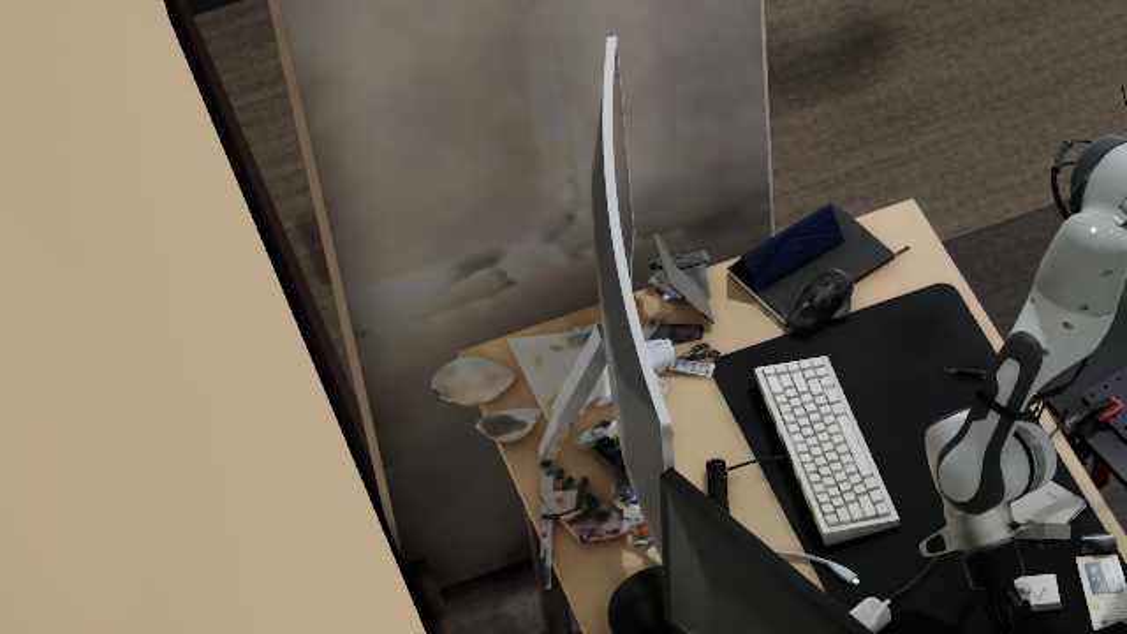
Query: Please tell me how long the pale flat disc is. In meters, please. Digits only.
Result: 0.12
Query: I'm wondering whether the black mouse at (832, 296) is less wide than 0.04 m. Reply YES or NO.
Result: NO
Query: From end to end, how long is the black mouse at (832, 296), in meters? Digits only.
Result: 0.11
Query: How far does the camera sit from the black mouse at (832, 296), in meters? Digits only.
Result: 4.32
Query: Say which is more distant from the camera: the monitor at (647, 428) or the pale flat disc.
Result: pale flat disc
